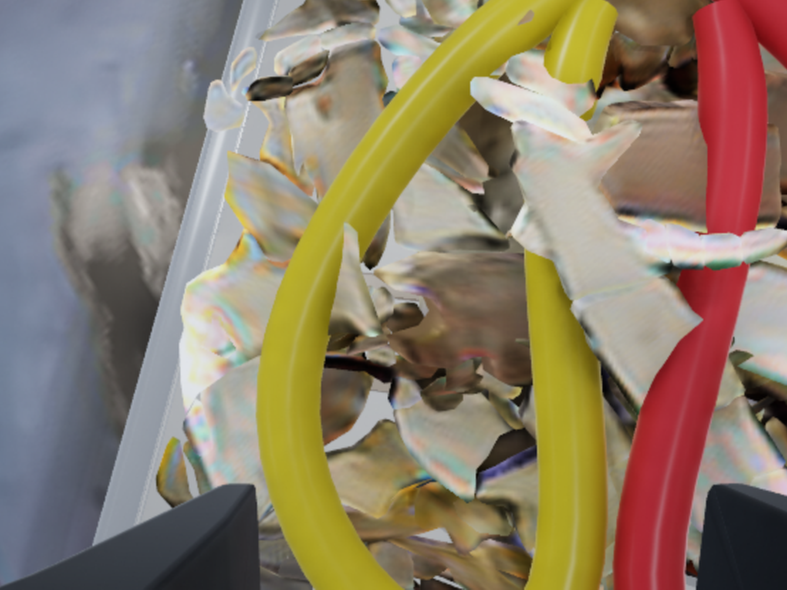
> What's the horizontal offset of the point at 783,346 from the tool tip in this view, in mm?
right: 52
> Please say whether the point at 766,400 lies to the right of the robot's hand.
yes
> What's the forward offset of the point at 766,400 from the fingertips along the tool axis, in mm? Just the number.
74
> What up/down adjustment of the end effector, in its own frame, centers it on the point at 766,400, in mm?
down: 20
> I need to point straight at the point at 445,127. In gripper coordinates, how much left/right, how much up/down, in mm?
right: 3, up: 21
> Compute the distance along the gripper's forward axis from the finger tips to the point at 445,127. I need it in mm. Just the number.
85
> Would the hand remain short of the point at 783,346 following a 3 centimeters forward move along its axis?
yes
